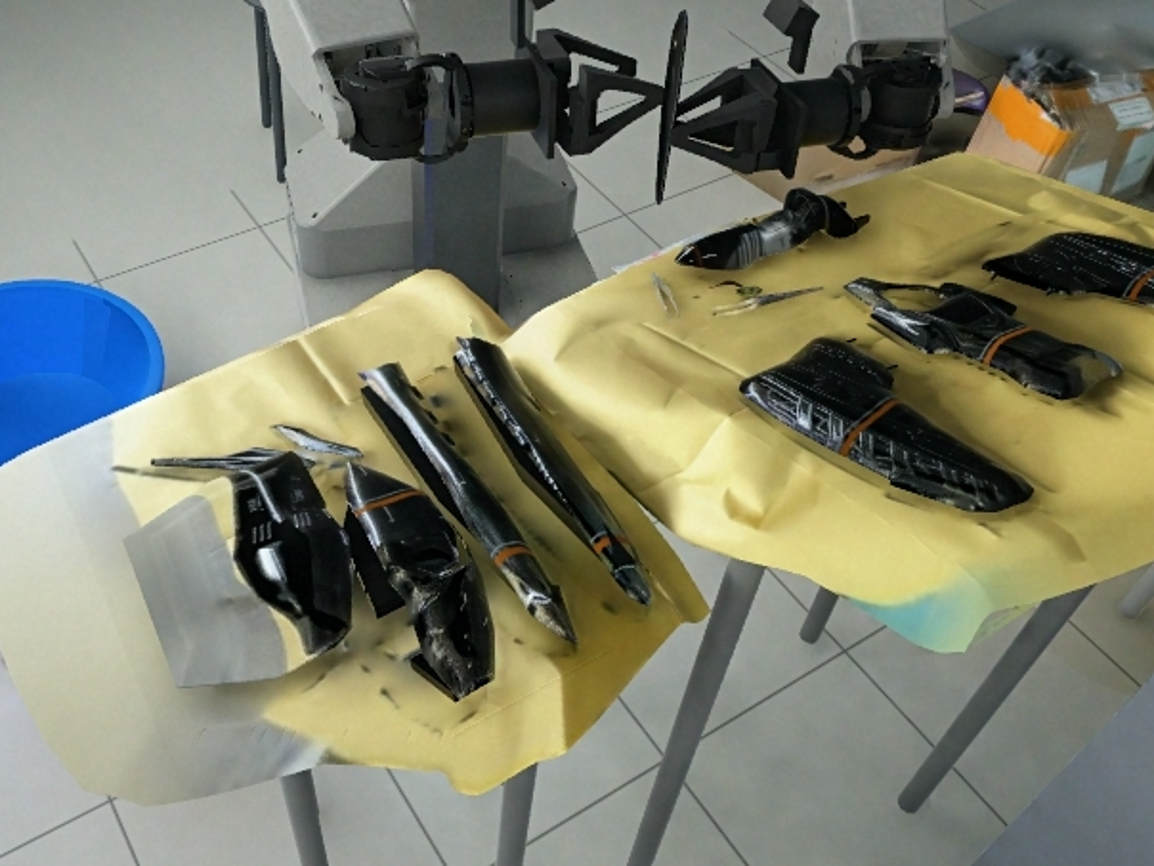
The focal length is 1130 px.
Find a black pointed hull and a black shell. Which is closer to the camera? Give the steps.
Black pointed hull: at (459, 656), depth ≈ 82.2 cm
Black shell: at (272, 538), depth ≈ 91.4 cm
Compare the depths: 82.2 < 91.4
Answer: black pointed hull
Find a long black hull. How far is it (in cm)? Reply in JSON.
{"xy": [459, 476], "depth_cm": 93.9}
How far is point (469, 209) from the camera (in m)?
1.690
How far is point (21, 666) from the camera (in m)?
0.922
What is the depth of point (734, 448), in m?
0.918
